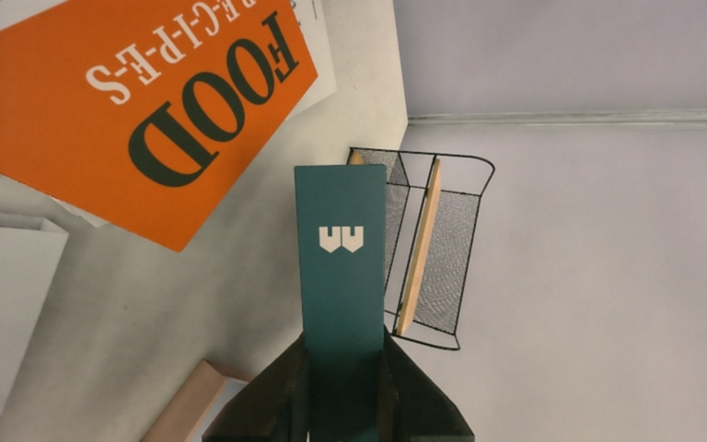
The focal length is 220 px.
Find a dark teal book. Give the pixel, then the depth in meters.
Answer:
(352,264), 0.102 meters

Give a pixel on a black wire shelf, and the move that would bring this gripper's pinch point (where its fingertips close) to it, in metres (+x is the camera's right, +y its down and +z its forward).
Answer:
(426, 219), offset (0.121, -0.079, 0.204)

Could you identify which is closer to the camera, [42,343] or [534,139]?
[42,343]

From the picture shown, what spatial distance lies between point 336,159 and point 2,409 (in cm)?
38.0

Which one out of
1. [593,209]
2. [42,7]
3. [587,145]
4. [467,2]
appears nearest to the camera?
[42,7]

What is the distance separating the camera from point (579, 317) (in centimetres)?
45.2

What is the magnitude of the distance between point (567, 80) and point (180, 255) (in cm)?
87.4

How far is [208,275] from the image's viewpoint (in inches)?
8.81

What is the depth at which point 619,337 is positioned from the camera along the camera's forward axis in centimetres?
42.2

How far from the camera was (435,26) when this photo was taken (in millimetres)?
553

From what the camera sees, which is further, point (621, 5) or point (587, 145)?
point (587, 145)

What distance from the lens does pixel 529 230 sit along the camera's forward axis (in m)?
0.550

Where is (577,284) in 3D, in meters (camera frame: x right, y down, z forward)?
(0.481, 0.137, 0.475)

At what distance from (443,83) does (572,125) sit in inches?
14.73

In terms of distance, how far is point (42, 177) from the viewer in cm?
7.6

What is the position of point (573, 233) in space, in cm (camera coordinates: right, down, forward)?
(51.7, 2.9, 51.9)

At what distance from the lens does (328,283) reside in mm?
104

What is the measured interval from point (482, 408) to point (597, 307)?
0.311 m

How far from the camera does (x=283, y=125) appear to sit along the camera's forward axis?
10.82 inches
